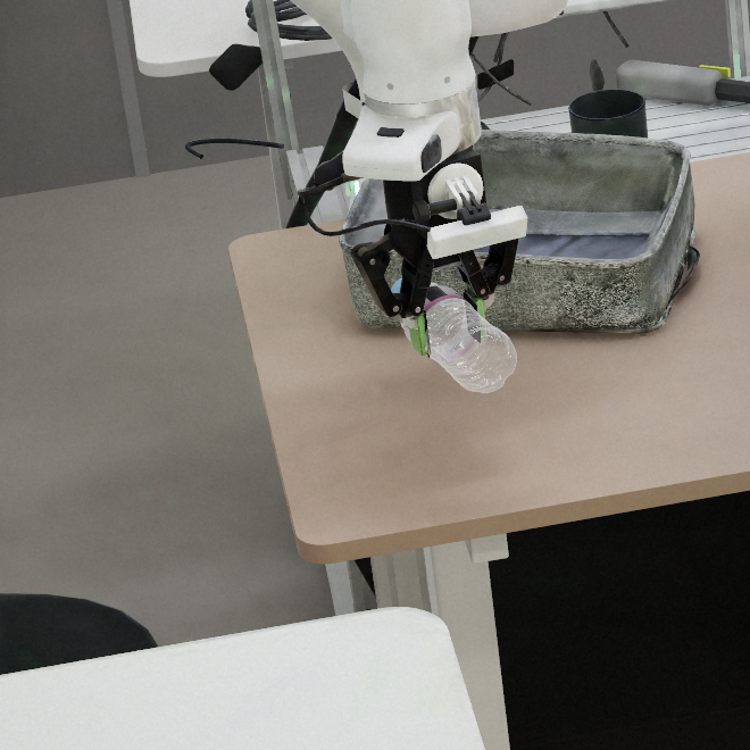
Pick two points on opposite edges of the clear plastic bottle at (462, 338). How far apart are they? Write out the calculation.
True size ≈ 5.1 cm
Edges: (440, 364), (481, 317)
Apparent size = √((481 - 440)² + (364 - 317)²) = 62 px
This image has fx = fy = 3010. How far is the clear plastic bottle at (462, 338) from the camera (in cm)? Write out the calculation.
Depth = focal length × true size / apparent size = 3010 × 5.1 / 62 = 247.6 cm
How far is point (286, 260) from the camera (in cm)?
280.6
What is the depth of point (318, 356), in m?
2.62
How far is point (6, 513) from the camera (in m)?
4.28
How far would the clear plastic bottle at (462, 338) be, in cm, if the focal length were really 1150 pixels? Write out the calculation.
Depth = focal length × true size / apparent size = 1150 × 5.1 / 62 = 94.6 cm
